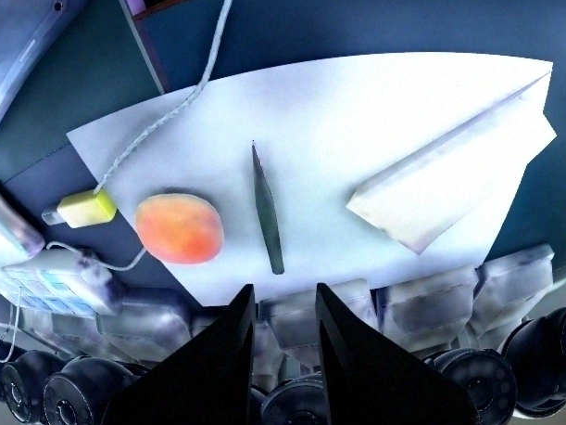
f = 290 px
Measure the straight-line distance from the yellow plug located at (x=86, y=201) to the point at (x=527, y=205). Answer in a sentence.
distance from the yellow plug located at (x=86, y=201) to the point at (x=527, y=205) is roughly 35.3 cm
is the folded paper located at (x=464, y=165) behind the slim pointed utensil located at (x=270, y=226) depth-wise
no
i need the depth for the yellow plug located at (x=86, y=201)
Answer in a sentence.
The camera is separated from the yellow plug located at (x=86, y=201) by 16.0 cm.
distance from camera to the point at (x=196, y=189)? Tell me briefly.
The depth of the point at (x=196, y=189) is 17.2 cm.
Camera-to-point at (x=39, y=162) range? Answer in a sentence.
Measured from the camera, the point at (x=39, y=162) is 14.9 cm away.
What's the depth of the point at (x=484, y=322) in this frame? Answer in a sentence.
The distance from the camera to the point at (x=484, y=322) comes out to 27.4 cm.
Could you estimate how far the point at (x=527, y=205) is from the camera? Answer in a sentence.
From the lens, the point at (x=527, y=205) is about 19.4 cm away.
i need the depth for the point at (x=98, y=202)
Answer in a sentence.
Looking through the camera, the point at (x=98, y=202) is about 16.2 cm away.
